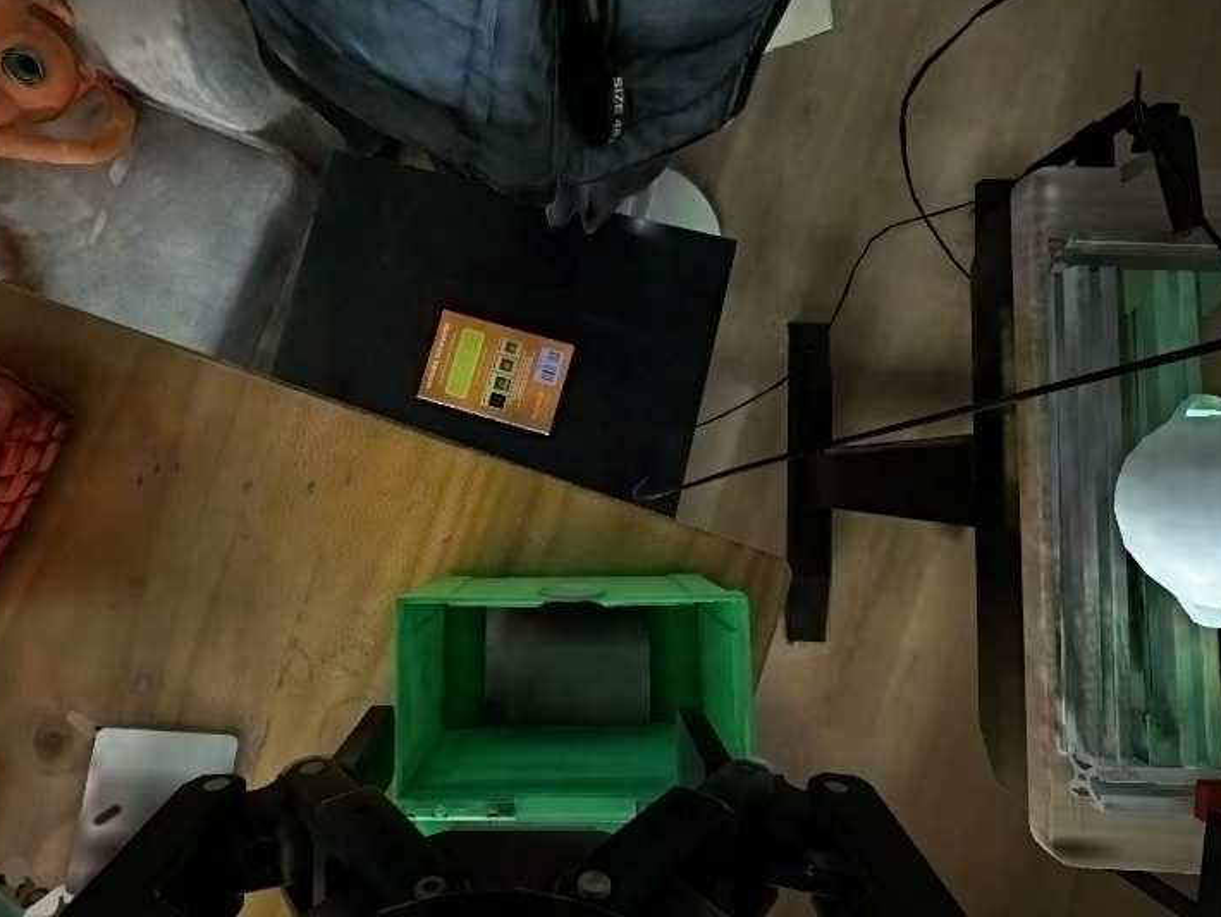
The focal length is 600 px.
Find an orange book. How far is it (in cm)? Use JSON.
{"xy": [508, 370], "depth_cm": 83.8}
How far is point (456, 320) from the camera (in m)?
0.845
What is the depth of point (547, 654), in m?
0.276
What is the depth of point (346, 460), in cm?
30.1
